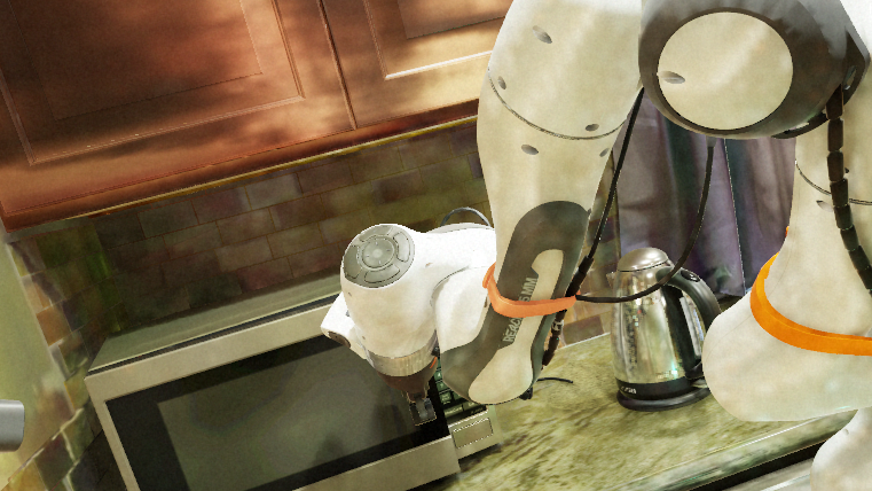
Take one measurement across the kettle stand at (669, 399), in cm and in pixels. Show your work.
Actual size ≈ 13.5 cm
Edges: (617, 401), (703, 399)
Size in the image = √((703 - 617)² + (401 - 399)²) = 86 px
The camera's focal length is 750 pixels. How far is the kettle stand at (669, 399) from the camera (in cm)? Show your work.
Distance from the camera = focal length · actual size / size in the image = 750 · 13.5 / 86 = 117.7 cm
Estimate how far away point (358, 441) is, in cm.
104.4
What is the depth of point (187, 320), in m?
1.18
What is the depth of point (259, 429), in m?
1.00
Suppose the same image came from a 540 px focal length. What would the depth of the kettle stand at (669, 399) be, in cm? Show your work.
Distance from the camera = focal length · actual size / size in the image = 540 · 13.5 / 86 = 84.8 cm
